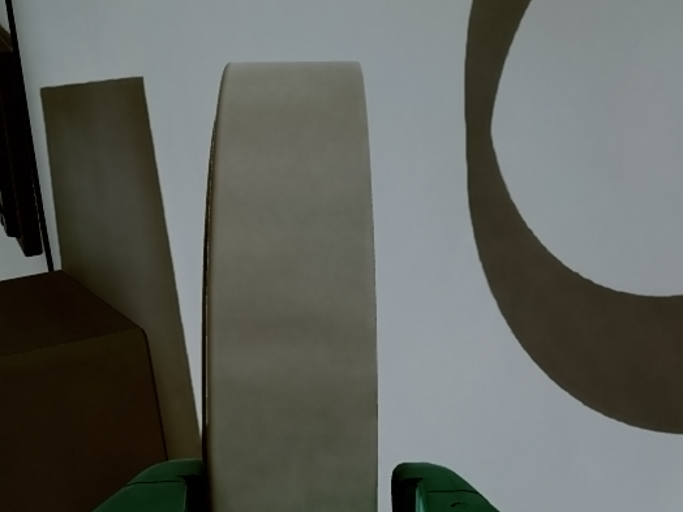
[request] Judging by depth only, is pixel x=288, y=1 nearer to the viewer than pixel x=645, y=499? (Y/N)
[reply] N.
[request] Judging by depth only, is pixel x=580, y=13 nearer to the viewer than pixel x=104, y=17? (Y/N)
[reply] Y.
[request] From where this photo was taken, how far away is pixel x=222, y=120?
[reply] Approximately 5.5in.
